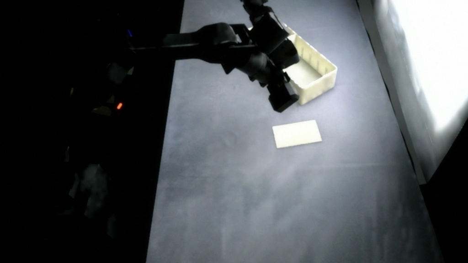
<question>Could you tell me how long the cream rectangular panel at (306, 134) is in the real world? (Unit: cm)</question>
<answer>approx. 11.2 centimetres</answer>
<question>Looking at this photo, what's the depth of the cream rectangular panel at (306, 134)? (Unit: cm)</question>
<answer>approx. 90.0 centimetres</answer>
